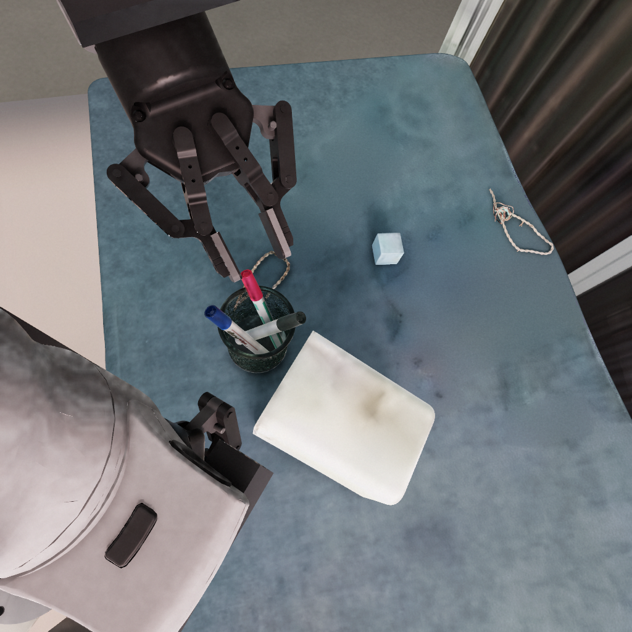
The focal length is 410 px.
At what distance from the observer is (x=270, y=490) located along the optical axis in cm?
49.5

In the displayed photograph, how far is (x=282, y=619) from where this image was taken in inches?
17.77

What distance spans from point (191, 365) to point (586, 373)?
0.563 meters

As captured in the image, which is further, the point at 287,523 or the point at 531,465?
the point at 531,465

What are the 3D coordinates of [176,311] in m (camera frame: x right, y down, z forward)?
(-0.191, -0.006, 0.558)

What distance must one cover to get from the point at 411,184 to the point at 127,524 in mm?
645

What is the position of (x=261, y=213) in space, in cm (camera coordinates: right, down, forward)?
(-4.1, -7.7, 30.8)

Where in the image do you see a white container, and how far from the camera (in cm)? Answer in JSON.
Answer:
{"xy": [376, 445], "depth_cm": 40.4}

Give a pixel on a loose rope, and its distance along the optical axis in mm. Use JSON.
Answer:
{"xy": [502, 216], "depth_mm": 665}

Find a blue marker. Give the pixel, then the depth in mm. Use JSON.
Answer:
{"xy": [247, 343], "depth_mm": 491}

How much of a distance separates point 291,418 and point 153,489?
24.1cm

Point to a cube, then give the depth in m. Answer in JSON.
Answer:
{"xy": [390, 249], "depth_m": 0.591}

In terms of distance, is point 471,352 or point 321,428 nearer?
point 321,428

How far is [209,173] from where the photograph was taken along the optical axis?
28.1cm

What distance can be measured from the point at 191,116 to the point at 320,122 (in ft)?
1.589

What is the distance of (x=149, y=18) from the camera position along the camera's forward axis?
210 millimetres

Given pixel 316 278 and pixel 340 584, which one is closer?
pixel 340 584

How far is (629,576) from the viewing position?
1.670 feet

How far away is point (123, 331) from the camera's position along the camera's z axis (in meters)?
0.540

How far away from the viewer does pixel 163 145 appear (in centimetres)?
26.8

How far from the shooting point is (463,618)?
0.472 meters
